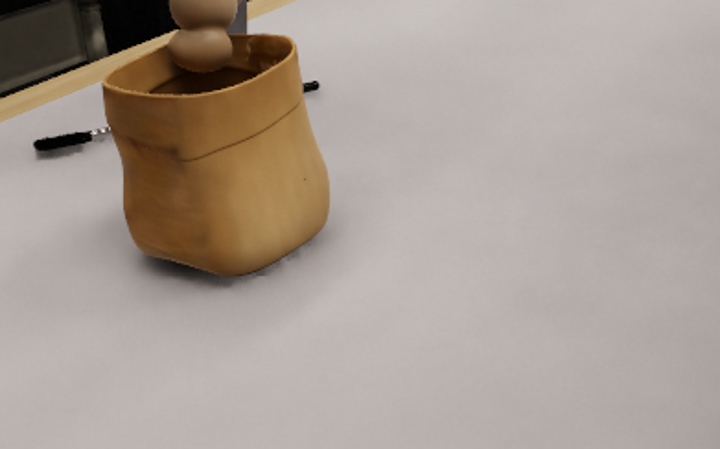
Check whether the distance from the camera to the brown sack shaped holder near (x=236, y=188) exceeds 20cm.
[a] No
[b] Yes
Answer:
[b]
So how far away from us is the surface at (x=207, y=405) in this picture?
[a] 19.6cm
[b] 58.5cm
[c] 28.2cm
[d] 40.7cm
Answer:
[c]
Guess how far the surface at (x=472, y=363) is from the lens.
[a] 47.1cm
[b] 28.9cm
[c] 76.6cm
[d] 17.8cm
Answer:
[b]
From the camera, how far is the surface at (x=706, y=330)?
[a] 20.4cm
[b] 29.4cm
Answer:
[b]
the depth at the surface at (x=205, y=238)?
[a] 71.0cm
[b] 33.2cm
Answer:
[b]
